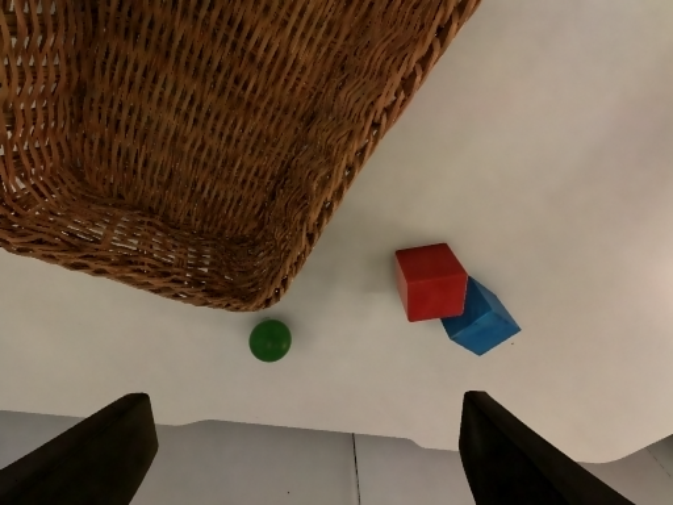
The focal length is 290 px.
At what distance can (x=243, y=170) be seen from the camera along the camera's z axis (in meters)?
0.20

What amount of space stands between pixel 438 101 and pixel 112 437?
0.24 metres

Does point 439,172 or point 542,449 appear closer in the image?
point 542,449

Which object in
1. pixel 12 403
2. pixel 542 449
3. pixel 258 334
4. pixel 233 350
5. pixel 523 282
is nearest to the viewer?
pixel 542 449

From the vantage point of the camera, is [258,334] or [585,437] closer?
[258,334]

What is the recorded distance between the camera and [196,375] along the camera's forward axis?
0.37m

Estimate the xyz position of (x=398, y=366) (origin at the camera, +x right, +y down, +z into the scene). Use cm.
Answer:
(8.3, 15.2, 38.7)

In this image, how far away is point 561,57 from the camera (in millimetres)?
193

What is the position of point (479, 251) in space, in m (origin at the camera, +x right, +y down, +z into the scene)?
(0.139, -0.001, 0.283)

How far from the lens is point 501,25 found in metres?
0.18

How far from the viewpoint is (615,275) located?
313 mm

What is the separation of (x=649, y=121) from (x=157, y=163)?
14.33 inches

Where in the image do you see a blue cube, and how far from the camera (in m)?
(493,318), 0.266 m

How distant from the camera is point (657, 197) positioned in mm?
260

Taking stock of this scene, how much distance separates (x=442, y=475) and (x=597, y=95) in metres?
0.60

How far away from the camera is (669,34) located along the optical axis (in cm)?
18.9

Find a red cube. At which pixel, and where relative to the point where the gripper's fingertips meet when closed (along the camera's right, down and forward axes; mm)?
(435,268), offset (92, -38, 157)

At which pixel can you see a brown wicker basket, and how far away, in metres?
(416, 42), 0.134 metres

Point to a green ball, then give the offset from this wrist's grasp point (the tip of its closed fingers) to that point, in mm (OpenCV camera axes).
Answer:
(272, 332), offset (-55, 28, 204)

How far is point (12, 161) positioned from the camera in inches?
6.40

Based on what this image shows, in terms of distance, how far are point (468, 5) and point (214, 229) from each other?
20.4 centimetres
